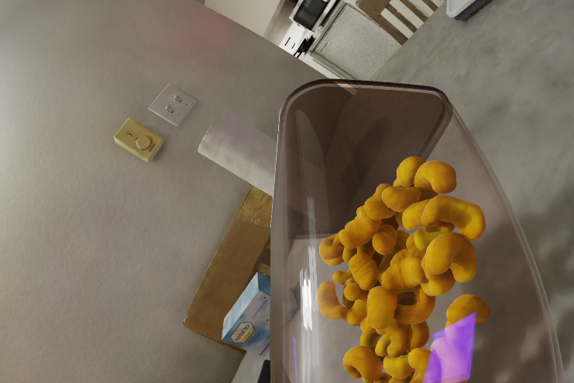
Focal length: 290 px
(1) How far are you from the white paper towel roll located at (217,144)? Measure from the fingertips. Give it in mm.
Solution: 389 millimetres
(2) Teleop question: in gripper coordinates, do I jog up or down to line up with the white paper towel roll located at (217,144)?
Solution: up
